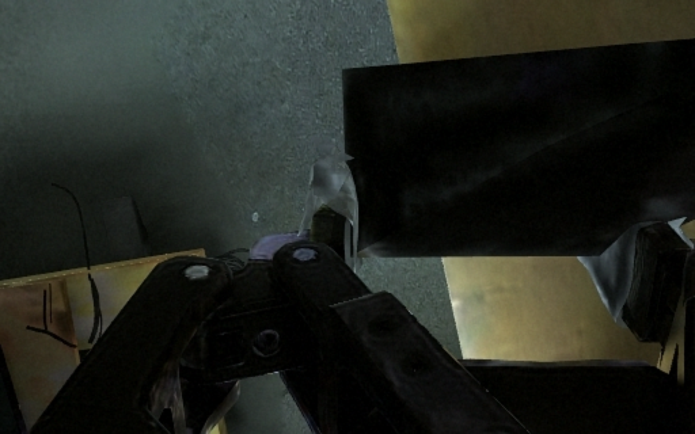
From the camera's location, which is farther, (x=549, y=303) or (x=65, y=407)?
(x=549, y=303)

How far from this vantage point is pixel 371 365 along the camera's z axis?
0.087m

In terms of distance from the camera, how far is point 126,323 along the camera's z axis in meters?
0.100

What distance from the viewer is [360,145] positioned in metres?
0.150

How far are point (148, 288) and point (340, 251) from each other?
0.121 ft

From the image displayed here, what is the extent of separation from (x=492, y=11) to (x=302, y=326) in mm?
161

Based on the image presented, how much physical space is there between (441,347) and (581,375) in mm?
23

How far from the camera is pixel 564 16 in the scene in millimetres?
234

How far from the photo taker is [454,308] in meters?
0.261

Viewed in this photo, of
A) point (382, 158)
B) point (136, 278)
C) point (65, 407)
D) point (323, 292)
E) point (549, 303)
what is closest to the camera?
point (65, 407)

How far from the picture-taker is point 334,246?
0.420 ft

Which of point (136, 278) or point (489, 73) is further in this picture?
point (136, 278)

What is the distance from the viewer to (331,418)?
10.4 cm

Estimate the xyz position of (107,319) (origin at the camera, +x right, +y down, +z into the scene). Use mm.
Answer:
(-412, 176, 1148)

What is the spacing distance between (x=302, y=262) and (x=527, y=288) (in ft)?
0.528

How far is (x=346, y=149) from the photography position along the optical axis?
0.155 m

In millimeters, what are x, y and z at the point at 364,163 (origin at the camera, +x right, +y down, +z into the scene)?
(4, -12, 150)
